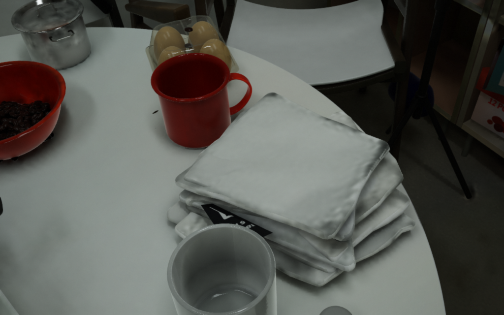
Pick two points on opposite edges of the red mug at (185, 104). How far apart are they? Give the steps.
Real size ~ 10.7 cm
Opposite edges: (165, 130), (221, 60)
Size in pixels = sqrt((221 - 165)**2 + (130 - 60)**2) = 90 px
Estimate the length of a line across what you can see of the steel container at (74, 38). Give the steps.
Real size ~ 8.6 cm
Opposite edges: (27, 50), (88, 35)
Size in pixels = sqrt((88 - 27)**2 + (50 - 35)**2) = 63 px
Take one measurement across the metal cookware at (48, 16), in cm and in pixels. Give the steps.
Real size ~ 9.9 cm
Opposite edges: (11, 16), (79, 16)
Size in pixels = 79 - 11 = 68 px
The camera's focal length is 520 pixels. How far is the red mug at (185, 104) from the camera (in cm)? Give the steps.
Distance = focal length * real size / size in pixels = 520 * 10.7 / 90 = 61.8 cm
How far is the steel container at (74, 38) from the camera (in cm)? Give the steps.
Distance = focal length * real size / size in pixels = 520 * 8.6 / 63 = 71.0 cm
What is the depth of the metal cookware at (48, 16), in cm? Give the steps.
Distance = focal length * real size / size in pixels = 520 * 9.9 / 68 = 75.7 cm
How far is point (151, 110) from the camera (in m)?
0.676
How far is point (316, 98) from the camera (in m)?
0.677
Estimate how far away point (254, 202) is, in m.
0.465
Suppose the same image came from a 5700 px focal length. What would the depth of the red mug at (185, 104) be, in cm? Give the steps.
Distance = focal length * real size / size in pixels = 5700 * 10.7 / 90 = 677.7 cm
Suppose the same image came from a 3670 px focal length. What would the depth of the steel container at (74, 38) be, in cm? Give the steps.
Distance = focal length * real size / size in pixels = 3670 * 8.6 / 63 = 501.0 cm
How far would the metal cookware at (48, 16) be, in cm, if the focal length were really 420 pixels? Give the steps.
Distance = focal length * real size / size in pixels = 420 * 9.9 / 68 = 61.1 cm
